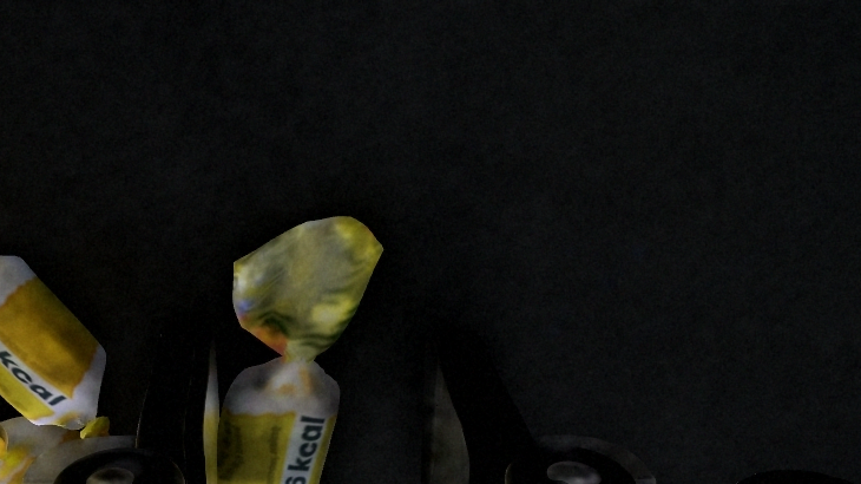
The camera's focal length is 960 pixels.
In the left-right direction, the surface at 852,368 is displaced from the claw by 78 millimetres to the right.
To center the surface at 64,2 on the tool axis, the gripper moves 34 millimetres to the left and 53 millimetres up.
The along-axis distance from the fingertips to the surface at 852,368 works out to 8 millimetres.
